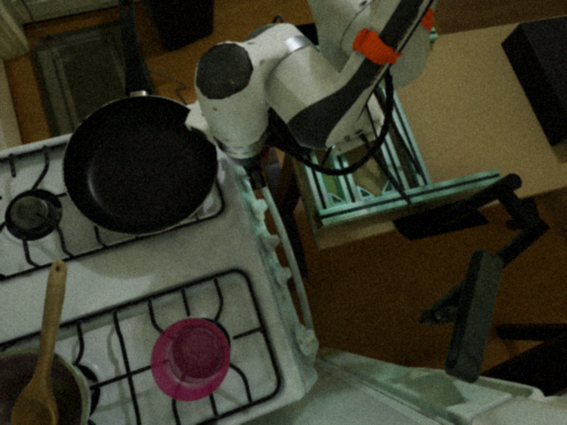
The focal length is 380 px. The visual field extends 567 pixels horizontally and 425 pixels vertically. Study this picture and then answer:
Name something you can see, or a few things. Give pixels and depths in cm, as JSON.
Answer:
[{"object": "pink bowl", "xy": [189, 369], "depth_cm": 61.6}, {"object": "wooden spoon", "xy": [45, 412], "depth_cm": 54.7}, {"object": "stove grate", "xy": [216, 414], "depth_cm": 60.4}, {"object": "long slim bar", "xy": [299, 285], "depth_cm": 86.2}, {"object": "black frying pan", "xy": [115, 158], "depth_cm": 70.6}, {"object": "knob", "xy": [269, 242], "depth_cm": 76.2}]

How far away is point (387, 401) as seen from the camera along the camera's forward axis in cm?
61.8

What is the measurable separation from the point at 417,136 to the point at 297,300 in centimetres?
86.2

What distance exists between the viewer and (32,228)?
0.71m

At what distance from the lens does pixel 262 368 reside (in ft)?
2.23

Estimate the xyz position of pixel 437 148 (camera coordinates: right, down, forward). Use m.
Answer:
(0.423, -0.177, 1.048)

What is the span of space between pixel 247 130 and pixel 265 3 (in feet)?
6.04

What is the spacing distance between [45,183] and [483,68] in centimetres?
119.9

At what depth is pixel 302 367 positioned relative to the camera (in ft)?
2.27

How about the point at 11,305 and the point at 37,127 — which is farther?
the point at 37,127

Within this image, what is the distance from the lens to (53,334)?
49.9 centimetres

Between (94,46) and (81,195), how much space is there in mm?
1522

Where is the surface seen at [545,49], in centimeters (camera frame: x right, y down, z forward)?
(74.0, -46.2, 107.5)

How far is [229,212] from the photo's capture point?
28.67 inches

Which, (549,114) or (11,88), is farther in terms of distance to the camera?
(11,88)

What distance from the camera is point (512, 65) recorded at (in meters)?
1.15

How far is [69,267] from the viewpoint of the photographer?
672mm
